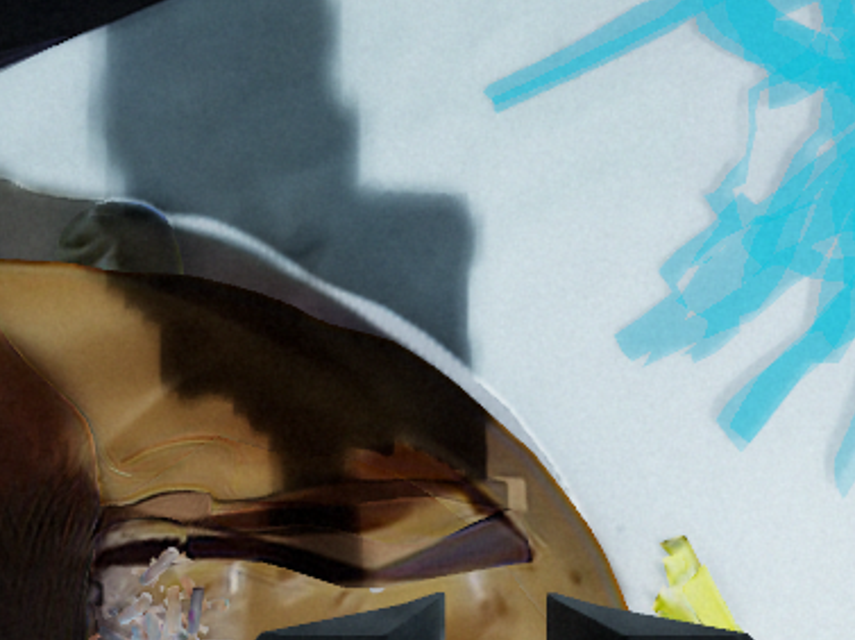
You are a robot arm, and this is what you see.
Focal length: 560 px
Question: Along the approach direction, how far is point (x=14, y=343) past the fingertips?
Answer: 4.3 centimetres

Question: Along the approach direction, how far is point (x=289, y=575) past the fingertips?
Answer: 8.2 centimetres

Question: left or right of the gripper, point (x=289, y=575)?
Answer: Left

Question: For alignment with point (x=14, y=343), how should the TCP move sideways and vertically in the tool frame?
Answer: Left 16.4 centimetres, up 7.0 centimetres

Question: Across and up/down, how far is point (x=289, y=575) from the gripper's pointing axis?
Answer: Left 8.2 centimetres, down 2.5 centimetres

